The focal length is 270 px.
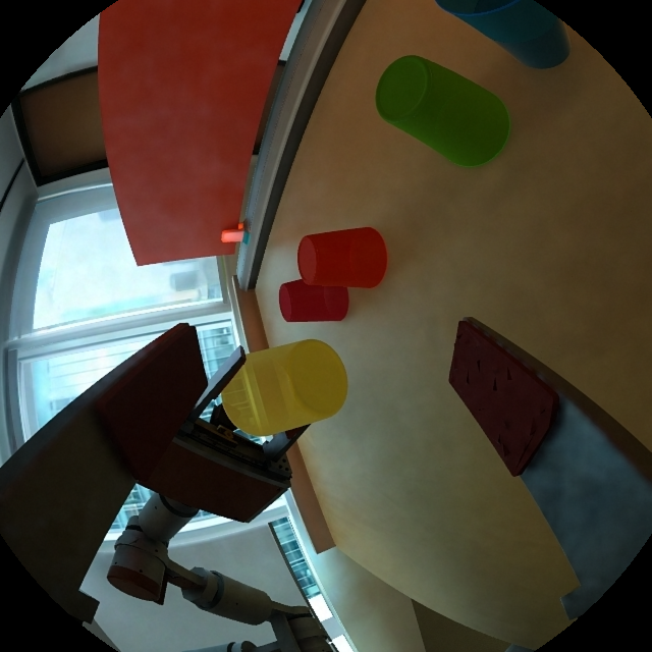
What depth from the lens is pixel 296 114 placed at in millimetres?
378

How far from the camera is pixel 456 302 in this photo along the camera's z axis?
8.45 inches

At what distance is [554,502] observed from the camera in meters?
0.03

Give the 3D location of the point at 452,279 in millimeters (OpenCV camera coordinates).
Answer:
(112, -41, 214)

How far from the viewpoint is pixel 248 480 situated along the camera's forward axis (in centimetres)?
21.1

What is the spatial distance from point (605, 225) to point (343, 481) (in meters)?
0.58

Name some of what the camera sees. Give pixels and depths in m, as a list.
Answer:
- yellow plastic cup (311, 391): 0.165 m
- bright red plastic cup (355, 253): 0.270 m
- green plastic cup (460, 117): 0.116 m

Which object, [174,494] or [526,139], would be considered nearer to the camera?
[526,139]

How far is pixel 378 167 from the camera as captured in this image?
0.869ft

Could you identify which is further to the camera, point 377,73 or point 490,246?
point 377,73

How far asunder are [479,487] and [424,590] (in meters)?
0.31

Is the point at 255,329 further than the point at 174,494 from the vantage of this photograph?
Yes

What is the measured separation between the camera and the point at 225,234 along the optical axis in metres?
0.65

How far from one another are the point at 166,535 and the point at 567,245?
0.46m

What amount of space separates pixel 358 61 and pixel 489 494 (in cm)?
54.1

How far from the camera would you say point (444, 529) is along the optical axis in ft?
0.80

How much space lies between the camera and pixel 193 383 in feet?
0.23

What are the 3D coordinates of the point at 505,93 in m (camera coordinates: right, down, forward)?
(0.138, -0.178, 0.113)
